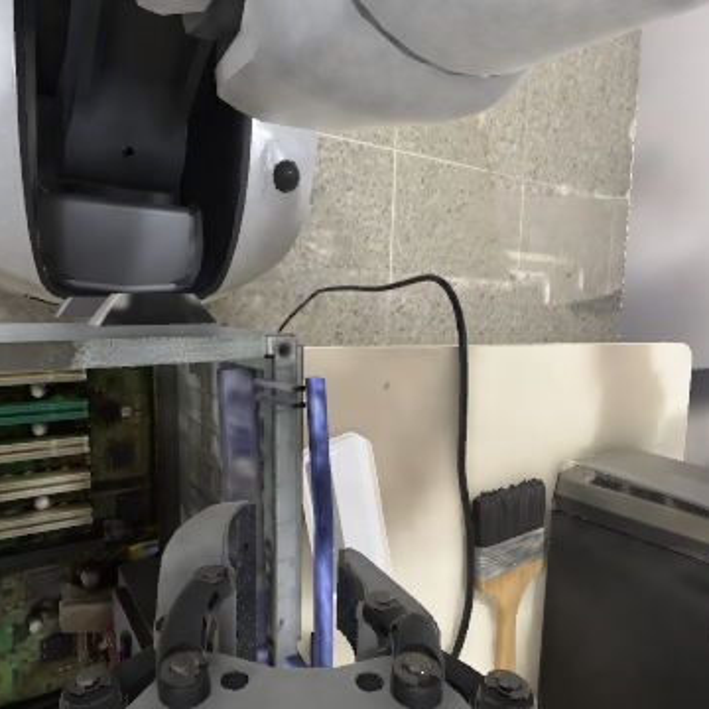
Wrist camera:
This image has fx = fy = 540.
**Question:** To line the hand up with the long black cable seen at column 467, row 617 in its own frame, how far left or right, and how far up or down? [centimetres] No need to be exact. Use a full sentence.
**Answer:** The alignment correction needed for the long black cable seen at column 467, row 617 in the gripper frame is 17 cm right and 21 cm down.

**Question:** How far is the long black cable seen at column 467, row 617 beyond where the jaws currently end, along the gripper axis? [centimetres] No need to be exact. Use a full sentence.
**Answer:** Ignoring sideways offset, the long black cable seen at column 467, row 617 is ahead of the fingertips along the gripper's pointing direction by 32 cm.

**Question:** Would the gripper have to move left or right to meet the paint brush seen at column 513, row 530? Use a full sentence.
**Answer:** In this image, the paint brush seen at column 513, row 530 sits on the gripper's right.

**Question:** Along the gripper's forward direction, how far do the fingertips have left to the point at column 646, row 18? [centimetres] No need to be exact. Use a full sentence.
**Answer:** The point at column 646, row 18 lies ahead of the gripper tips, along the gripper axis, by 5 cm.

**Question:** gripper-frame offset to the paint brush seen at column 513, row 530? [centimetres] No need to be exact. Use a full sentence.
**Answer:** Measured from the fingertips in the tool frame, the paint brush seen at column 513, row 530 lies 22 cm right, 14 cm down and 34 cm forward.

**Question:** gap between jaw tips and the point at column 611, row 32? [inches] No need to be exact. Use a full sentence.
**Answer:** From the end effector fingertips to the point at column 611, row 32 it is 10 in.

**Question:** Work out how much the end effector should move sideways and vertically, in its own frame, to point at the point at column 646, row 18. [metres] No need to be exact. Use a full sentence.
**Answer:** Aligning the claw with the point at column 646, row 18 in the gripper frame takes 0.14 m right and 0.20 m up.

